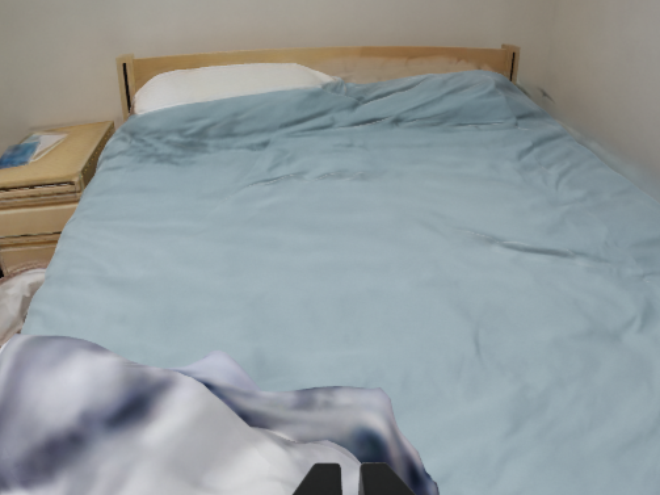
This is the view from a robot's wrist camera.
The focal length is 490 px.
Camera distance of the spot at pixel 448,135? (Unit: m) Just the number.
1.308

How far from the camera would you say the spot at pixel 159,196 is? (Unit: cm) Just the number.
104.5

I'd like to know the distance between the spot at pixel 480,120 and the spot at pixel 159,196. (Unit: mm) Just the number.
956

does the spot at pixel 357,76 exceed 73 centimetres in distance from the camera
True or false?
true

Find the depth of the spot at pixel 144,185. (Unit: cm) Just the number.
108.4

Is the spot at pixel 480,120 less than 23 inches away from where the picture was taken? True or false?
false

